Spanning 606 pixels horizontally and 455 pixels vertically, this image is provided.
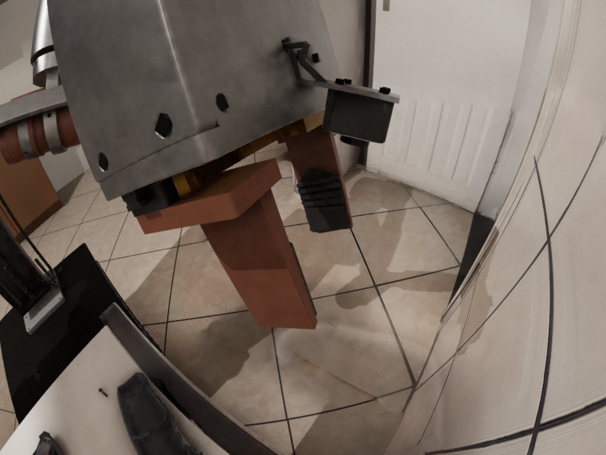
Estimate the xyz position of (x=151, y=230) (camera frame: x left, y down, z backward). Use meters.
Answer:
(0.043, 0.000, -0.073)

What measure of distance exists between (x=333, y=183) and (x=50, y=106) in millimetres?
301

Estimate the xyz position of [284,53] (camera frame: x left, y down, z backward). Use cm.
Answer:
(0.7, -5.9, -8.4)

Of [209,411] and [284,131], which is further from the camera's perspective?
[209,411]

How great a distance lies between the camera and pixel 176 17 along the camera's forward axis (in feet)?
0.133

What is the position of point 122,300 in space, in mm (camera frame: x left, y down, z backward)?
(541, 208, -711)

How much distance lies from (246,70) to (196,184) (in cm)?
3.2

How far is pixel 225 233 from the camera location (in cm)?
9.1

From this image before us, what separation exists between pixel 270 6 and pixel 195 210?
0.075 metres

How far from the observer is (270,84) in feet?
0.242

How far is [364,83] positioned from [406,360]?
137.1 centimetres

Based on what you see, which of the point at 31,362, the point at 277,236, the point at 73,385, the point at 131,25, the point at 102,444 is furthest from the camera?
the point at 31,362

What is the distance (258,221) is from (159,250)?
1.383 m

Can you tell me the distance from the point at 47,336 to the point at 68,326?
8.9 cm

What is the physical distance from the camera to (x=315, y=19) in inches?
4.92

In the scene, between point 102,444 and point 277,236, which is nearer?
point 277,236

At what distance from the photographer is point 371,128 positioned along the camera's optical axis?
95 millimetres

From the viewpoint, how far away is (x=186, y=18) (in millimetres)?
43

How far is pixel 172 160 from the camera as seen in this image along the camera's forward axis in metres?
0.052

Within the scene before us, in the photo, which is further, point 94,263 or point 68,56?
point 94,263

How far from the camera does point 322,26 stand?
0.447ft

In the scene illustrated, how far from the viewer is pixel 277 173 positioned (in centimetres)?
8.0

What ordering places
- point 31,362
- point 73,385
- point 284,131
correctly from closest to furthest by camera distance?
point 284,131, point 73,385, point 31,362
